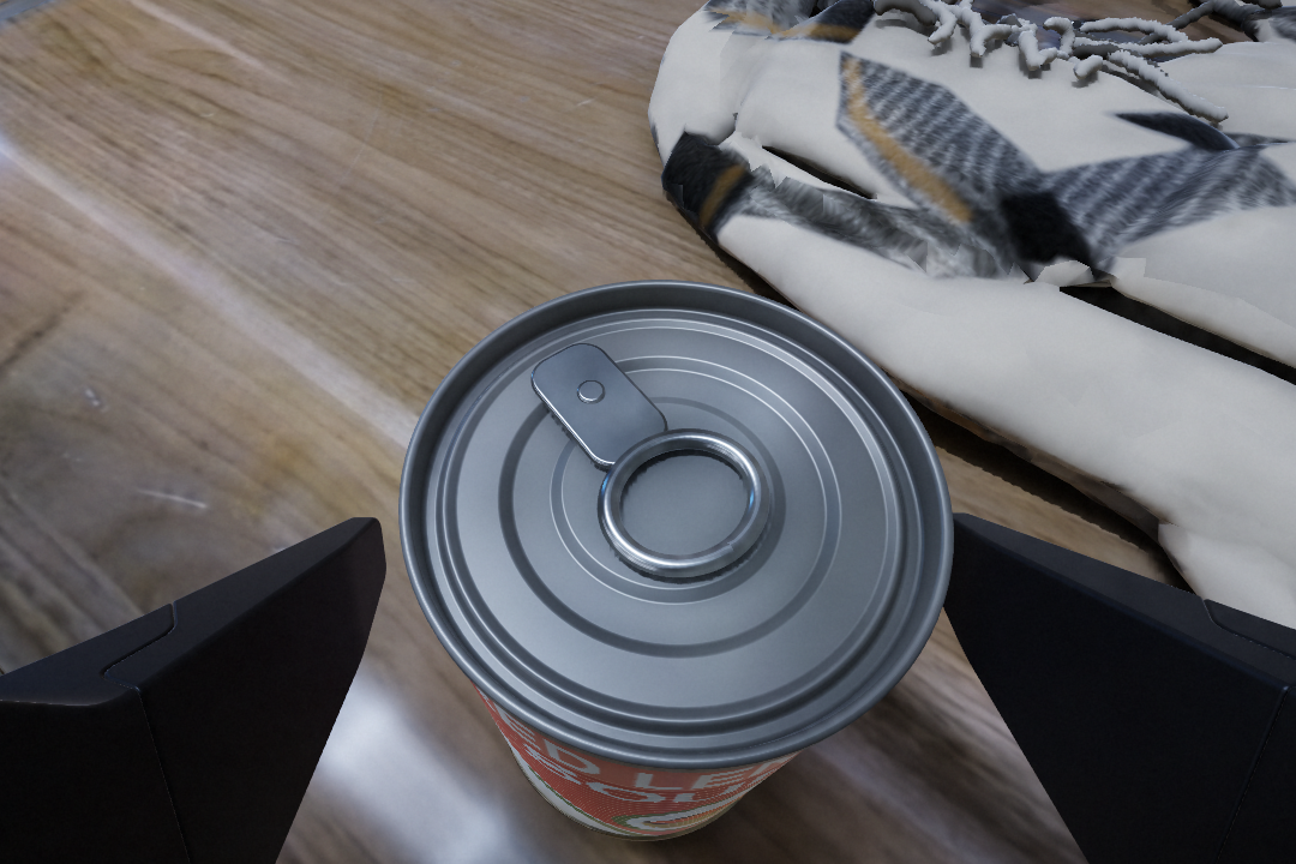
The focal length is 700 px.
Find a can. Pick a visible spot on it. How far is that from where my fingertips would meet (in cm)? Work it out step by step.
Where the fingertips would meet: pixel (654, 547), depth ≈ 11.1 cm
Can: pixel (678, 480), depth ≈ 9.1 cm
Forward = object depth − fingertip depth = 9.1 − 11.1 = -2.0 cm
Right of the fingertips ≈ 0.1 cm
Down from the fingertips ≈ -1.2 cm
Distance = √(forward² + right² + down²) = √((-2.0)² + 0.1² + (-1.2)²) = 2.3 cm
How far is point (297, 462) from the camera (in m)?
0.21
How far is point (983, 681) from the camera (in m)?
0.10
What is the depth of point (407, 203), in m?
0.27
